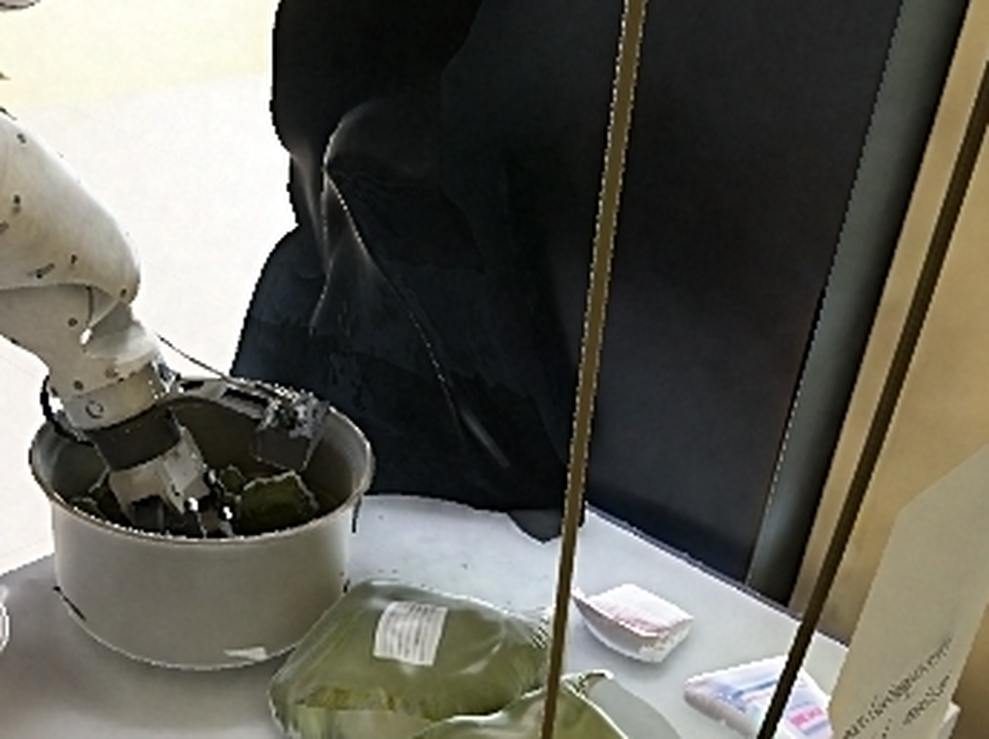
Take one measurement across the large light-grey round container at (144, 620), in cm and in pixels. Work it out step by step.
Actual size ≈ 20.2 cm
Opposite edges: (54, 548), (349, 533)
Apparent size = √((349 - 54)² + (548 - 533)²) = 295 px
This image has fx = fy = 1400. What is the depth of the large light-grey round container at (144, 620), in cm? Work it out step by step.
Distance from the camera = focal length × actual size / apparent size = 1400 × 20.2 / 295 = 95.9 cm
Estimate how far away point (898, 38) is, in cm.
96.9
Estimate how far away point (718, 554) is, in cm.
121.9
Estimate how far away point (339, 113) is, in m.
1.170
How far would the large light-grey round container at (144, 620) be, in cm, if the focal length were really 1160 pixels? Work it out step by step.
Distance from the camera = focal length × actual size / apparent size = 1160 × 20.2 / 295 = 79.4 cm
